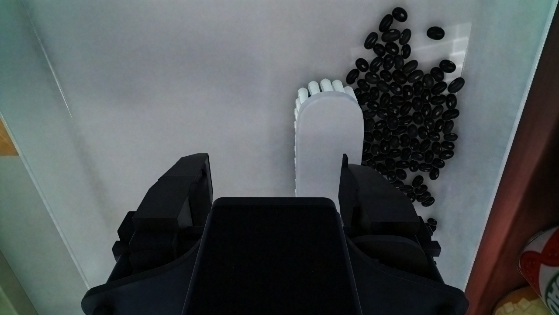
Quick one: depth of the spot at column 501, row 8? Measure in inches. 6.5 inches
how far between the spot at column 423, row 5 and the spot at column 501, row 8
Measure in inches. 1.4 inches
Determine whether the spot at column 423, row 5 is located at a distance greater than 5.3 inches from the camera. yes
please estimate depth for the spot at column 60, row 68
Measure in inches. 7.3 inches
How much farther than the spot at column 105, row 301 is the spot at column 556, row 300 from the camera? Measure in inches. 5.5 inches
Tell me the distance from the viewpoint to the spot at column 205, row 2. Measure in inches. 6.7 inches
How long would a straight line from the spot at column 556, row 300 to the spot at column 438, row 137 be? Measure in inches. 5.6 inches
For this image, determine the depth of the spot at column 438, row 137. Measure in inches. 8.1 inches
